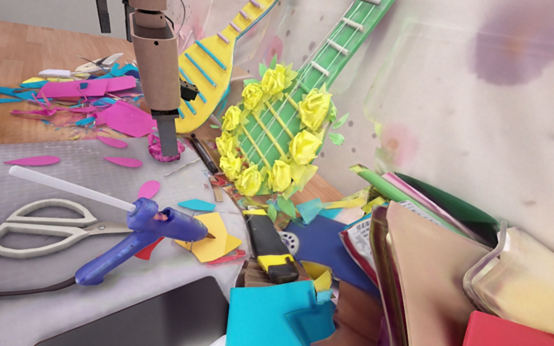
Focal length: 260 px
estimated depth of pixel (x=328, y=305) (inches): 10.2
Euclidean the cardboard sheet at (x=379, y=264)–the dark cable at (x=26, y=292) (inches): 12.6
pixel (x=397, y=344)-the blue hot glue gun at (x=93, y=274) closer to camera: pixel (x=397, y=344)
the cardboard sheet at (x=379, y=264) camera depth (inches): 7.9
